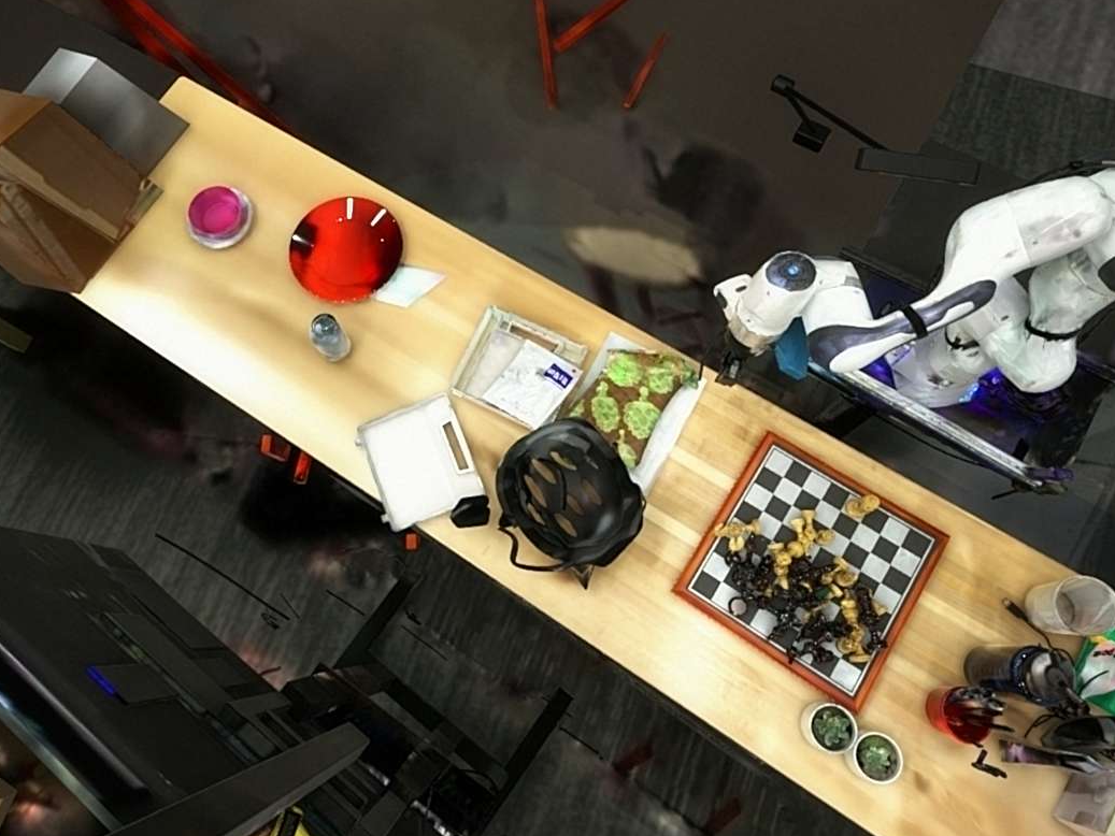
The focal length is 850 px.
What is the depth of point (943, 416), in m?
1.795
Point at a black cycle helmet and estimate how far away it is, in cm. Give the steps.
Pixel: (596, 541)
Edges: (507, 451), (617, 556)
Apparent span = sqrt((617 - 507)**2 + (556 - 451)**2) = 152 px
True span ~ 27.7 cm
Depth = focal length * true span / apparent span = 850 * 27.7 / 152 = 154.9 cm
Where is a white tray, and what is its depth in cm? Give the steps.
Pixel: (417, 485)
Edges: (396, 411), (437, 515)
Apparent span = sqrt((437 - 396)**2 + (515 - 411)**2) = 112 px
True span ~ 23.1 cm
Depth = focal length * true span / apparent span = 850 * 23.1 / 112 = 175.3 cm
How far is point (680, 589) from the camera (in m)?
1.597
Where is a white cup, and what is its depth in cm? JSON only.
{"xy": [1044, 609], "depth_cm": 147.3}
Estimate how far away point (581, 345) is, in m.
1.793
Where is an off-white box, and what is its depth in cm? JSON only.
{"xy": [470, 360], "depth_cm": 180.2}
